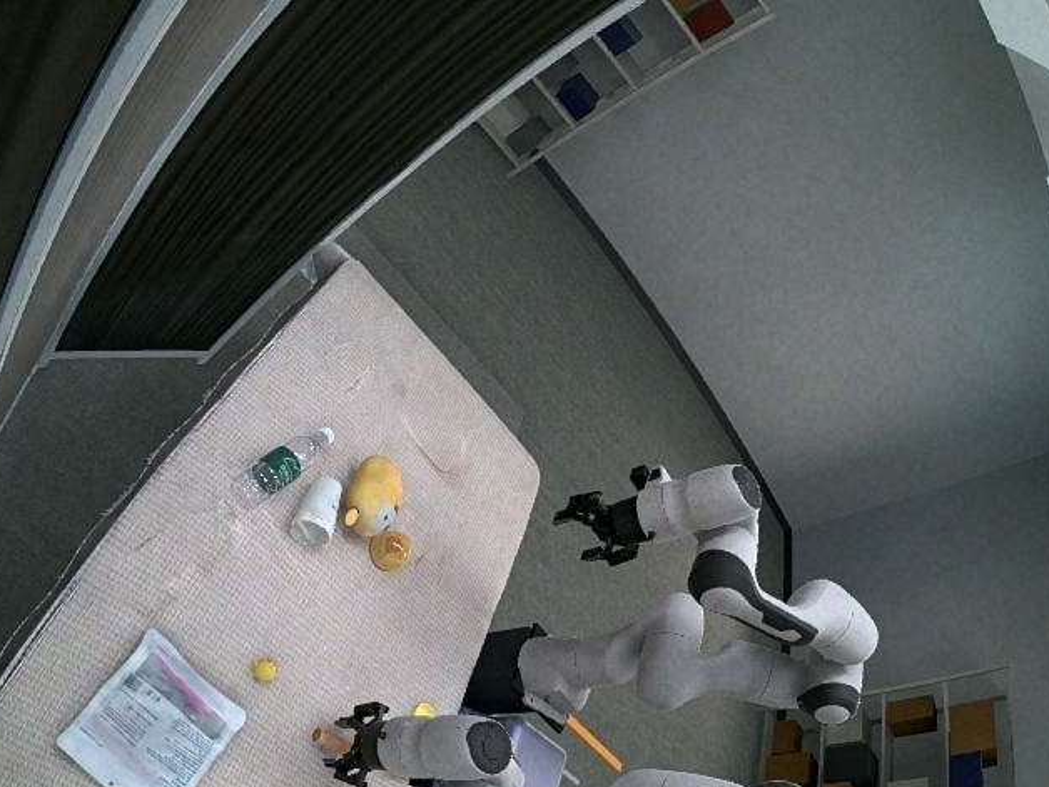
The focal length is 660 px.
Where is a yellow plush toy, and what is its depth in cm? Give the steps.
Position in the image: (381, 483)
Endpoints: (350, 485), (398, 507)
Size in the image = √((398 − 350)² + (507 − 485)²) = 53 px
Real size ≈ 9.6 cm
Depth = focal length × real size ÷ size in the image = 660 × 9.6 ÷ 53 = 119.5 cm
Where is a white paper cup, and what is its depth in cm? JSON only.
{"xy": [328, 500], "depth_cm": 108.9}
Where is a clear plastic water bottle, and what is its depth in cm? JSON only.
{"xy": [258, 480], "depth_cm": 100.3}
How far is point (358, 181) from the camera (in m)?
1.220
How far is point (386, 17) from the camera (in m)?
0.796
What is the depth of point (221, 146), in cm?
98.6
